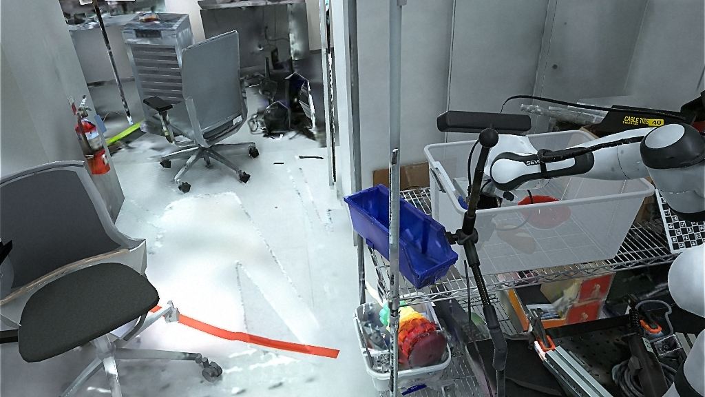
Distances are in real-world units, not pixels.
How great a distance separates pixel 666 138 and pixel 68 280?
1902mm

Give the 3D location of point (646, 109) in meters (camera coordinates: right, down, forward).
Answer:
(0.981, -0.295, 1.674)

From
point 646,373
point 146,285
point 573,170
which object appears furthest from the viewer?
point 146,285

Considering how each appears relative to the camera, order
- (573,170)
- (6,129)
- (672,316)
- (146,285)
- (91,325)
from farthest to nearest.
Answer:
(6,129) > (146,285) > (91,325) > (672,316) > (573,170)

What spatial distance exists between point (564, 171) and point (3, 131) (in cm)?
221.1

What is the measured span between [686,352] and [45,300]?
1.909 m

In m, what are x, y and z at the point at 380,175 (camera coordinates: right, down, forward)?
(0.138, -0.114, 2.484)

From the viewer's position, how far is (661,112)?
64.65 inches

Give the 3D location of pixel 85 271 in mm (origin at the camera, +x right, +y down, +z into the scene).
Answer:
(-998, 274, 1874)

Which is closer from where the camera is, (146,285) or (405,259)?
(405,259)

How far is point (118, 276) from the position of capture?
6.058 ft

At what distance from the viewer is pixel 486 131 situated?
85.5cm

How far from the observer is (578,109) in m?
2.121

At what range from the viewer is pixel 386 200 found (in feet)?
5.286

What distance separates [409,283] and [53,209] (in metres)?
1.521

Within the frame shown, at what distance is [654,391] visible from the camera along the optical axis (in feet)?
3.254

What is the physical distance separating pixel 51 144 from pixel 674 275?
2435 mm

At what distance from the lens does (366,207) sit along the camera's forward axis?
5.354 feet

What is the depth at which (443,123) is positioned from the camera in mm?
856

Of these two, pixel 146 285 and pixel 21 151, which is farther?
pixel 21 151

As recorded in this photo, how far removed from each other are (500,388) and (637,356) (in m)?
0.333

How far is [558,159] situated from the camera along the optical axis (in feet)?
3.495
